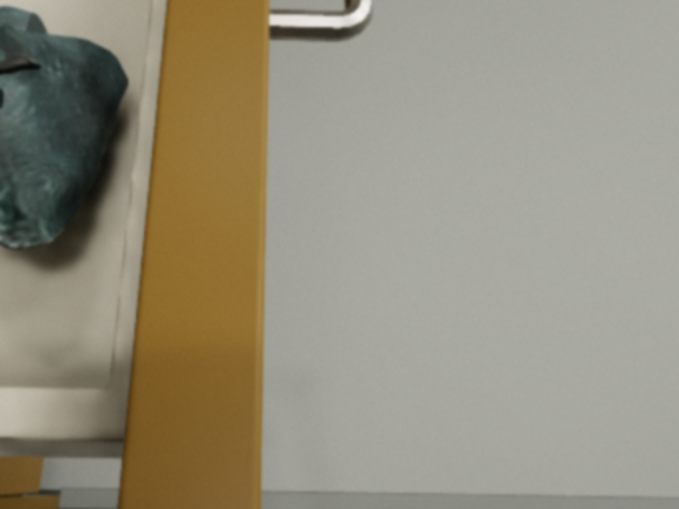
Is it pixel (162,392) or pixel (103,4) that's closer to the camera? Tell me briefly.
It looks like pixel (162,392) is nearer.
How far away from the viewer does pixel (263,37) sit in cm? Tell me briefly.
About 10.4 centimeters from the camera.
How do pixel (215,5) and pixel (93,328) compare, which is closer to the camera? Tell me briefly.
Pixel (215,5) sits closer.
camera to pixel (159,119) distance pls
[cm] Tell me briefly.
That's 9.6 centimeters.
Compute the norm of the vector from pixel (215,5) to pixel (162,392). [cm] Tell me briefly.
I get 6.9 centimeters.
Pixel (103,4) is how far from pixel (159,119) in cm? Tell me briefly.
That's roughly 20.2 centimeters.
